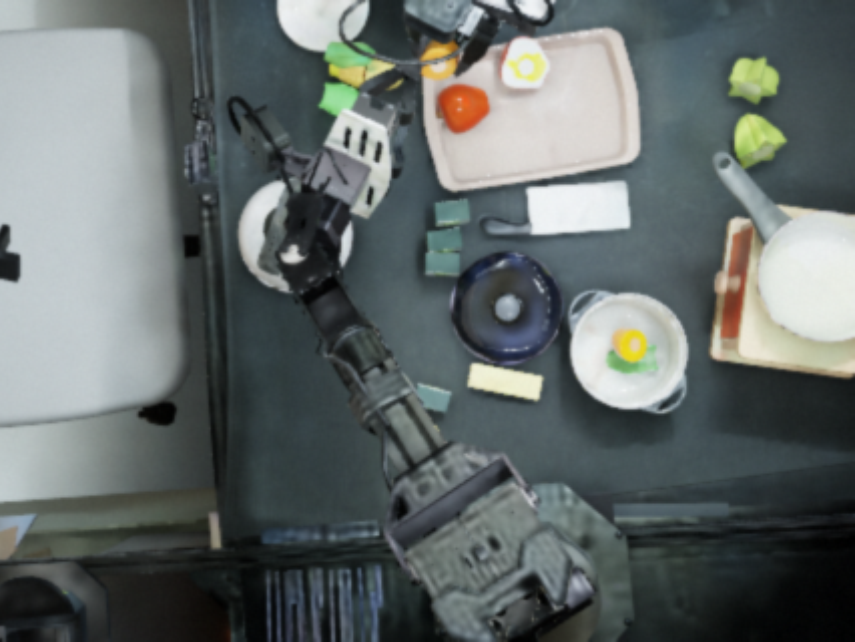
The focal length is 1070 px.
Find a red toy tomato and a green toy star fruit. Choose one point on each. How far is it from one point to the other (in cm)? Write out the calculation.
Red toy tomato: at (462, 113), depth ≈ 113.9 cm
Green toy star fruit: at (747, 77), depth ≈ 111.0 cm
Offset in the image plane ≈ 29.3 cm
Depth offset = 113.9 - 111.0 = 2.9 cm
Total distance = sqrt(offset in the image plane^2 + depth offset^2) = sqrt(29.3^2 + 2.9^2) = 29.4 cm
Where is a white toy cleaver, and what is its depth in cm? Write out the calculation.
Location: (564, 211)
Edges: (552, 187), (555, 232)
Apparent size = sqrt((555 - 552)^2 + (232 - 187)^2) = 45 px
Real size ≈ 5.0 cm
Distance = focal length * real size / apparent size = 1070 * 5.0 / 45 = 118.9 cm
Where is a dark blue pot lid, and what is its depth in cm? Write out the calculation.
Location: (522, 297)
Edges: (467, 267), (547, 347)
Apparent size = sqrt((547 - 467)^2 + (347 - 267)^2) = 113 px
Real size ≈ 12.0 cm
Distance = focal length * real size / apparent size = 1070 * 12.0 / 113 = 113.6 cm
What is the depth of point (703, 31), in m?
1.151
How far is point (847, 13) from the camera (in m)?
1.140
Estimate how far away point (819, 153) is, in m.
1.138
